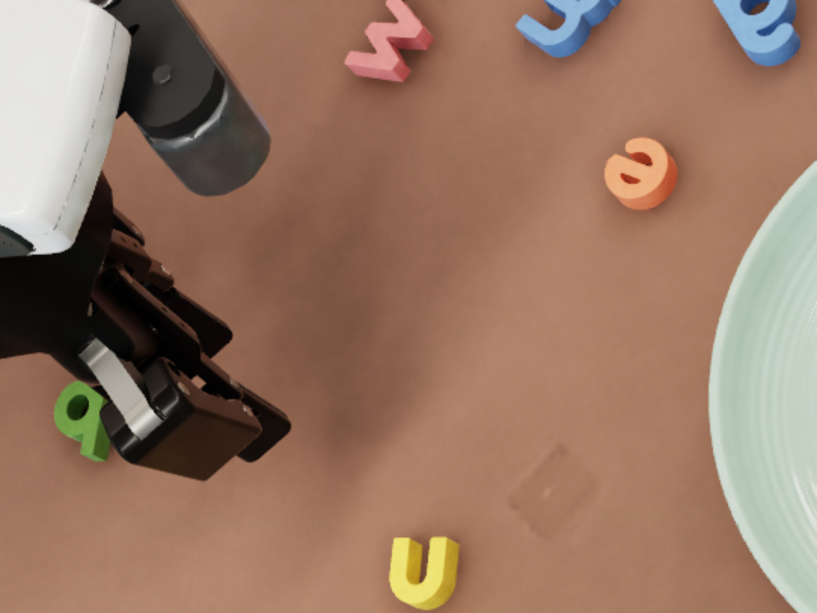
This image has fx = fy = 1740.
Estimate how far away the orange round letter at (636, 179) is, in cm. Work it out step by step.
Actual size ≈ 2.4 cm
Edges: (617, 197), (666, 152)
Size in the image = √((666 - 617)² + (197 - 152)²) = 67 px
Depth = focal length · actual size / size in the image = 1740 · 2.4 / 67 = 62.3 cm
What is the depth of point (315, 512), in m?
0.678
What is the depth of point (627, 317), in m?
0.637
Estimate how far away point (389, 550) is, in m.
0.655
